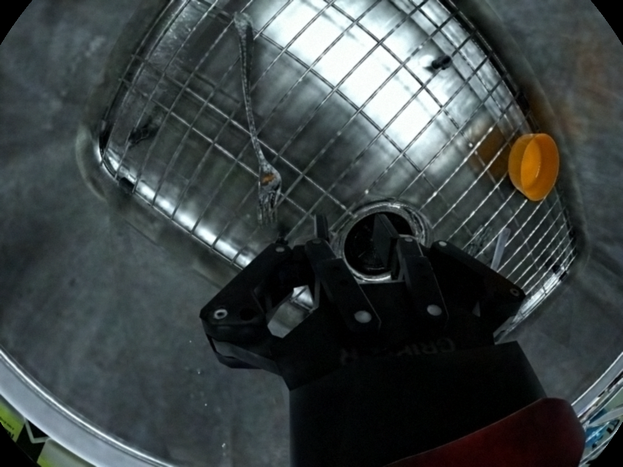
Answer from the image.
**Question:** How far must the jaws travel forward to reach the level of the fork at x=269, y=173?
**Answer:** approximately 0.047 m

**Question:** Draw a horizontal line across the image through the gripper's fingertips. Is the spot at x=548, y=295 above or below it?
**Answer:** below

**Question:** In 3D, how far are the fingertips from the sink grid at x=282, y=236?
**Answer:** approximately 0.091 m

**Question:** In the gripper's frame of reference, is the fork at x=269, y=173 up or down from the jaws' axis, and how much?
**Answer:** up 0.026 m

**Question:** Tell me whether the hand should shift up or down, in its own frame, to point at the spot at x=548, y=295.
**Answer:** down

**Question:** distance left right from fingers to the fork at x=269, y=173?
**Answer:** left 0.059 m

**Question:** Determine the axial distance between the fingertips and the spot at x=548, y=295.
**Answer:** approximately 0.055 m

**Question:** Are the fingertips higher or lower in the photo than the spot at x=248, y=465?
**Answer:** higher

